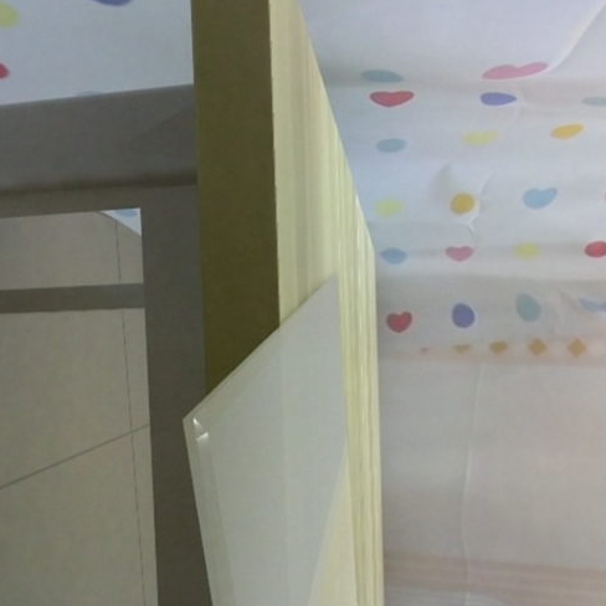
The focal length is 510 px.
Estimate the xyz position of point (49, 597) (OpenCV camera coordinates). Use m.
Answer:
(-0.553, 0.645, 1.061)

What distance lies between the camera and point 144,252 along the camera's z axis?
209 millimetres

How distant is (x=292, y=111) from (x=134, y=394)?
1421 mm

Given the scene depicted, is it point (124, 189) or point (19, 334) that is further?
point (19, 334)

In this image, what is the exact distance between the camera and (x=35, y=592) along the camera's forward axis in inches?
40.37

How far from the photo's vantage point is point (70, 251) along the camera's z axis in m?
1.26

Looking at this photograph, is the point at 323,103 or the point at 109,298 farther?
the point at 109,298

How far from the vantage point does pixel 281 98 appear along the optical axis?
0.566 ft

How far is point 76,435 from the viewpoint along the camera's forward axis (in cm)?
120.9

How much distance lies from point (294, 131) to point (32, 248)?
110.5 centimetres

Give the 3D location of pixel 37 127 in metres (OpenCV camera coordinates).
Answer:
(-0.102, -0.066, 0.213)

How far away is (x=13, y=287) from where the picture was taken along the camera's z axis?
1.07 metres

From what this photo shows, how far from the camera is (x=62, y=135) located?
0.21 metres

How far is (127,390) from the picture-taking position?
1.45 metres

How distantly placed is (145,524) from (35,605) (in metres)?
0.46

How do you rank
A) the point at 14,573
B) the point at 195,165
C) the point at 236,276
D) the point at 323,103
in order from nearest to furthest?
the point at 236,276, the point at 195,165, the point at 323,103, the point at 14,573

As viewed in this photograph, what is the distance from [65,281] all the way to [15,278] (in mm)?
155
